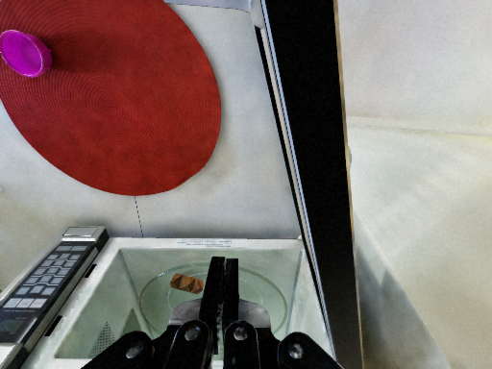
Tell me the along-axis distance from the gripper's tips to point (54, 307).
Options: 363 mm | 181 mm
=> 181 mm
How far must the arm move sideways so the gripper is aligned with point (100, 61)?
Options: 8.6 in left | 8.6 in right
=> 8.6 in left
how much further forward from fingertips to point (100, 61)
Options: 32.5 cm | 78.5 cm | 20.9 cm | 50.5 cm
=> 32.5 cm
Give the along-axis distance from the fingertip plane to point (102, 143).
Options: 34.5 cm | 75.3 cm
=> 34.5 cm
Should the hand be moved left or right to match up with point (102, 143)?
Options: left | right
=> left
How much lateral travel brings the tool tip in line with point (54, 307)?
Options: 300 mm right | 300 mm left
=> 300 mm left
